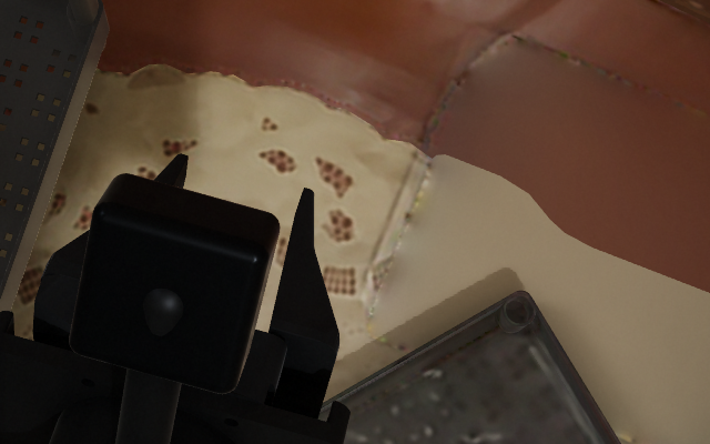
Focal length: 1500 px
<question>If I'm looking through this camera, how far away is the point at (227, 313)? Give it in centimeters.</question>
<answer>approximately 34.8 centimetres</answer>
<question>If I'm looking through this camera, how far away is the point at (188, 304)? Give it in centimeters.</question>
<answer>approximately 34.8 centimetres</answer>
<question>If I'm looking through this camera, how far away is the point at (194, 201)? Give it in centimeters.</question>
<answer>approximately 35.3 centimetres</answer>
<question>If I'm looking through this camera, how far away is the point at (129, 442)? Give it in centimeters.</question>
<answer>approximately 38.0 centimetres</answer>
